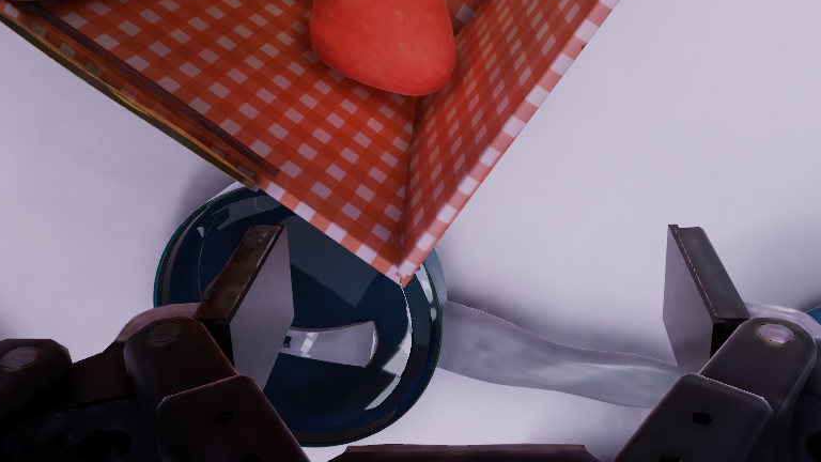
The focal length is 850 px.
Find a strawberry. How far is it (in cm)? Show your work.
Position in the image: (378, 30)
Opposite edges: (310, 21), (450, 21)
Span in pixels = 450 - 310 = 140 px
Physical span ≈ 4.5 cm
Distance from the camera = focal length * physical span / span in pixels = 850 * 4.5 / 140 = 27.3 cm
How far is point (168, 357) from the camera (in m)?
0.119
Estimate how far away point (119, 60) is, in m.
0.237
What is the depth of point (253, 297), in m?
0.146
